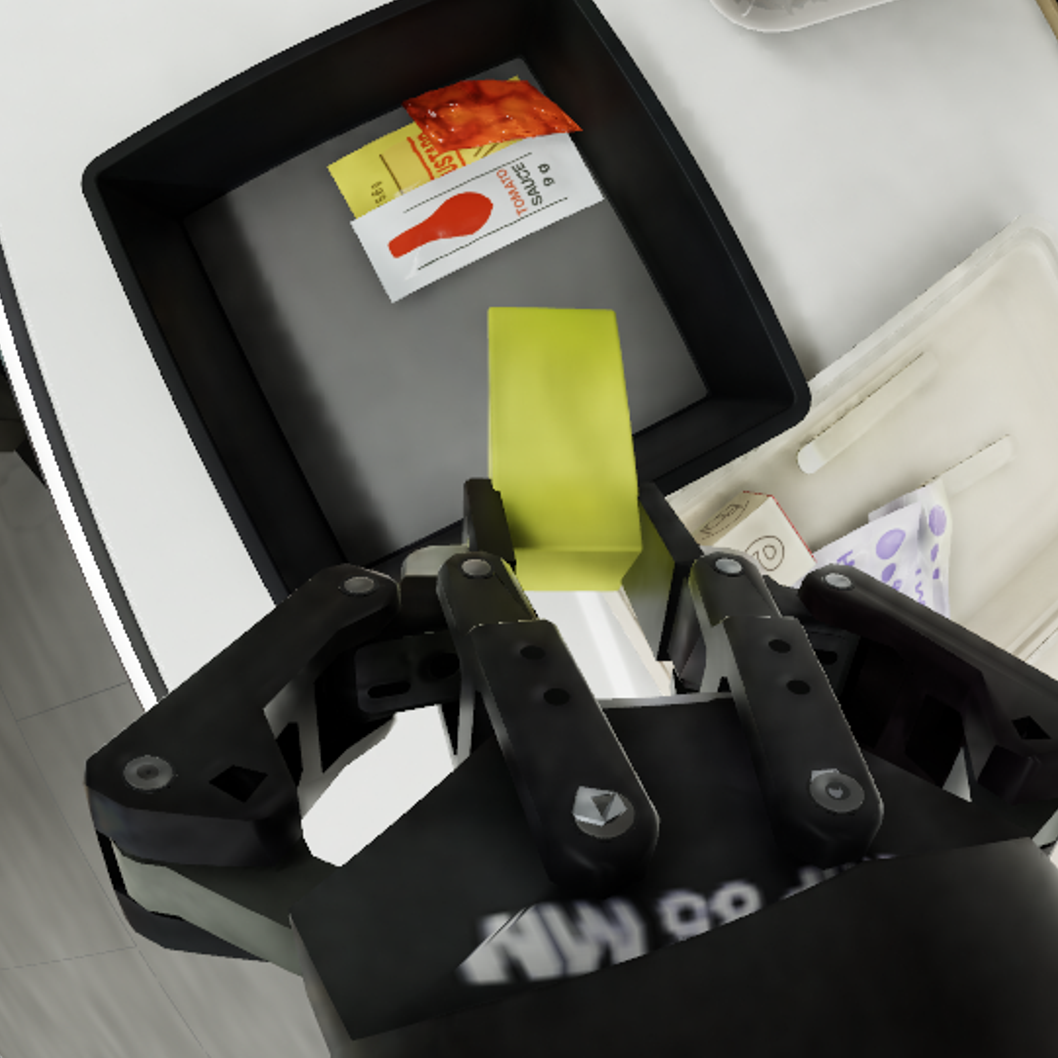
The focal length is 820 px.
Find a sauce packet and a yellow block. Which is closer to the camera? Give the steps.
Sauce packet: pixel (499, 182), depth ≈ 27.6 cm
Yellow block: pixel (572, 435), depth ≈ 16.8 cm
Depths: 16.8 < 27.6
Closer: yellow block
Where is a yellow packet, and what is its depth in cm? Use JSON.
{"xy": [362, 182], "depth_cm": 27.9}
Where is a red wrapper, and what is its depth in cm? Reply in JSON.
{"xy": [440, 114], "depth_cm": 27.6}
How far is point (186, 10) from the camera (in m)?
0.288
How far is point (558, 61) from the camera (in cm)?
26.0
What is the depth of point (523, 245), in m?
0.280
